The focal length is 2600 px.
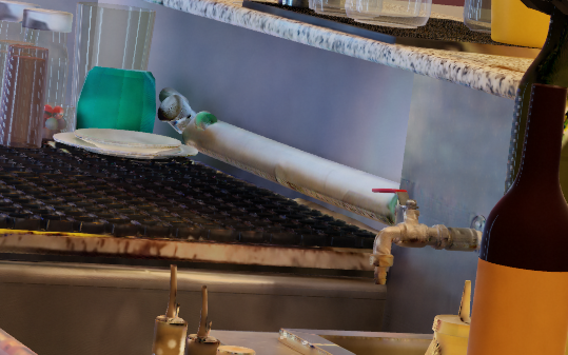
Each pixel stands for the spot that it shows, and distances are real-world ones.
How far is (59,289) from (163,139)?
2.750 ft

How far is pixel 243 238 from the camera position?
308.2 cm

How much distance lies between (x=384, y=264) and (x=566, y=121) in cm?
63.0

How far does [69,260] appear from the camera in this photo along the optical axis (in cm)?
305.1

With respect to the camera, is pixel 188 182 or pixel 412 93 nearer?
pixel 412 93

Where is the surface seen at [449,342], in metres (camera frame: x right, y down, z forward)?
(0.146, 0.146, 2.297)

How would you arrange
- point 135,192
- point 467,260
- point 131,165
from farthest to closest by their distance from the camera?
point 131,165 → point 135,192 → point 467,260

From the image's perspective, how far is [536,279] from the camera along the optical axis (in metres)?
1.999

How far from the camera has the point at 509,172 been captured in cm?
220.5

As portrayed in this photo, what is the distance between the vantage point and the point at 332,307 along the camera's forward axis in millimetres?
3116

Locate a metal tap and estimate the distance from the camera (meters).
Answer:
(388, 235), 2.781 meters

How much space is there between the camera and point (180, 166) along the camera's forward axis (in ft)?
12.070

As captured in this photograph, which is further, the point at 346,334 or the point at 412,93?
the point at 412,93

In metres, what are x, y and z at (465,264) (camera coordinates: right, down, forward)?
(0.207, 0.100, 2.964)

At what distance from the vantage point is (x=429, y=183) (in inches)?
120.49

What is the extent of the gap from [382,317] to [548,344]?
1.137m

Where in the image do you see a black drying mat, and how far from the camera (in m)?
(103, 209), 3.131 m

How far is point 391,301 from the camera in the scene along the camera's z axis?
312.8 cm

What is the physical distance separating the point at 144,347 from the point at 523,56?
55.4cm
